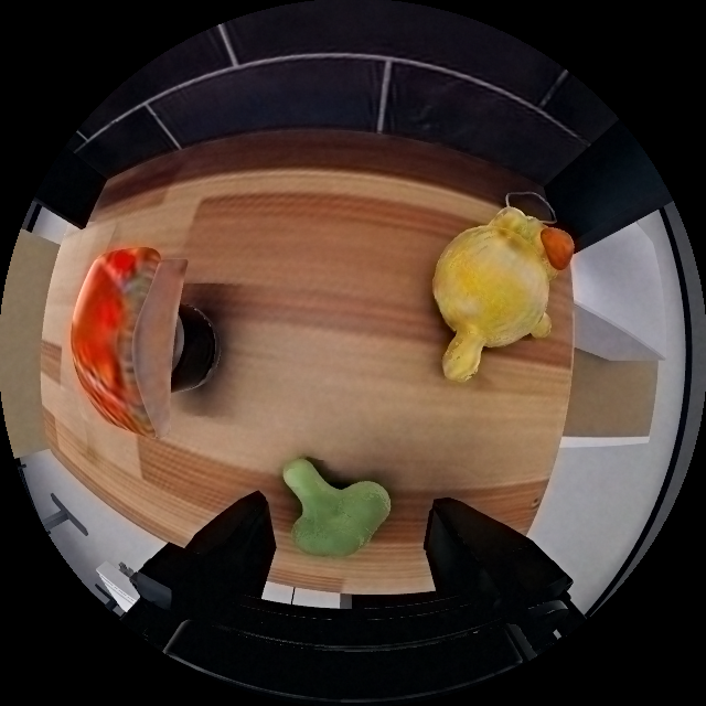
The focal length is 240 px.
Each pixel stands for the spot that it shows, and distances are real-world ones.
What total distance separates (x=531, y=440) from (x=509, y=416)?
22 mm

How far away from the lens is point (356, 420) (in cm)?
8.9

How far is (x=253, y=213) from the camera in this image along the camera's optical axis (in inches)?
3.56

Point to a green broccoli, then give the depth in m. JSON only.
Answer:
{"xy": [350, 514], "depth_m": 0.066}

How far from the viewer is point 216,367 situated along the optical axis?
0.087m

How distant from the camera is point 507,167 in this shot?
0.300ft

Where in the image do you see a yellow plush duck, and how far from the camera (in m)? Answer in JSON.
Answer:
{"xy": [498, 278], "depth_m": 0.054}

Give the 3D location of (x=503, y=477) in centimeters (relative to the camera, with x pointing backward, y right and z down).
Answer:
(-8.9, 7.1, 5.8)

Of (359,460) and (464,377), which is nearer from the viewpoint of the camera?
(464,377)

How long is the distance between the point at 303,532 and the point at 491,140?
193 mm

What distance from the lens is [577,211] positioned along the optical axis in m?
0.072

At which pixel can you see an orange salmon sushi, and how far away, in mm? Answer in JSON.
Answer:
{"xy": [143, 307], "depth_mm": 44}

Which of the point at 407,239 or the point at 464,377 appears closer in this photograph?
the point at 464,377

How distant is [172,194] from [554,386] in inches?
8.91

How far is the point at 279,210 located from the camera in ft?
0.297

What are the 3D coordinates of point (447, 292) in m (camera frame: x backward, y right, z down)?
(-0.067, 0.028, -0.018)

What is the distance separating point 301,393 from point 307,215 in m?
0.073

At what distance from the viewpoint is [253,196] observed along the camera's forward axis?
0.091 meters

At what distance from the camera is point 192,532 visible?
86 millimetres

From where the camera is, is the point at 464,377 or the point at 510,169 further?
the point at 510,169
